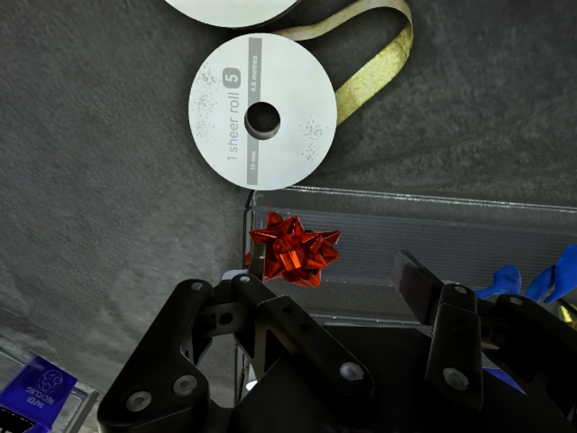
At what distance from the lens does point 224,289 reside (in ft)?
0.378

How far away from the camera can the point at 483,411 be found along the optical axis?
0.068 meters

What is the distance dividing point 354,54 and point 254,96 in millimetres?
62

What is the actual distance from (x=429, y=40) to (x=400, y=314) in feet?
0.700

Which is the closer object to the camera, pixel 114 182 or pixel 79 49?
pixel 79 49

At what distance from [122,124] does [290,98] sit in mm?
111

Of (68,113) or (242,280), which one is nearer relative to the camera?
(242,280)

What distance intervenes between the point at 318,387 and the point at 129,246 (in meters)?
0.204

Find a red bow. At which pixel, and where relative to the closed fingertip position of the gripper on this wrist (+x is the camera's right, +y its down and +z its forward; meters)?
(312, 254), offset (-0.009, 0.001, 0.013)

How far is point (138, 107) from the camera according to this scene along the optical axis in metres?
0.167

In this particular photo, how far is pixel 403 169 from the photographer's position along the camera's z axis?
188 millimetres

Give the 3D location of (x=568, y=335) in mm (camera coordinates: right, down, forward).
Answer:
(91, 39, 95)

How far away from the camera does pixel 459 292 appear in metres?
0.115

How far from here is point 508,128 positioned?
0.576 feet

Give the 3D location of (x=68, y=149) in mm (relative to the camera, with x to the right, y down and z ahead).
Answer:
(-149, -45, 180)

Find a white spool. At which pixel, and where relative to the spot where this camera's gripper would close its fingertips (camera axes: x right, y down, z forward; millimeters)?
(292, 72), offset (-22, -98, -29)

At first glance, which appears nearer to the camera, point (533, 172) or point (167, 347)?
point (167, 347)

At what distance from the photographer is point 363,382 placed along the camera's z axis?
66 millimetres

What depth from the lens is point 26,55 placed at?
15.2cm
